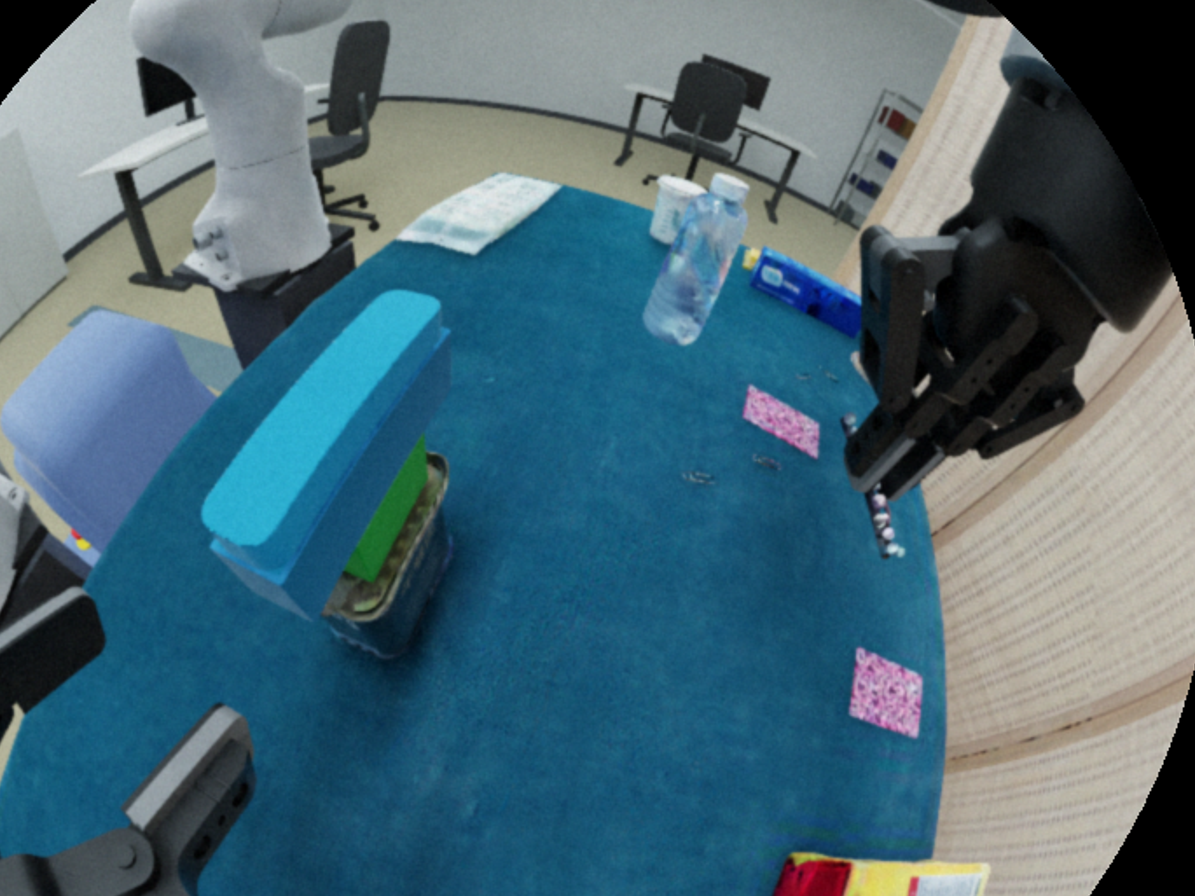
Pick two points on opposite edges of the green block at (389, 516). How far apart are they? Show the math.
Real size: about 6.5 cm
Edges: (358, 576), (426, 448)
Size in pixels = sqrt((426 - 358)^2 + (576 - 448)^2) = 145 px
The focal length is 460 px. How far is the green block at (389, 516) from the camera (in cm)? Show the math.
Distance = focal length * real size / size in pixels = 460 * 6.5 / 145 = 20.6 cm
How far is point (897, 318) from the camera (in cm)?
9.9
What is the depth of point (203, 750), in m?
0.067
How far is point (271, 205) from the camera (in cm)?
36.7
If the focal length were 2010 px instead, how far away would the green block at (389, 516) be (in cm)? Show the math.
Distance = focal length * real size / size in pixels = 2010 * 6.5 / 145 = 90.1 cm
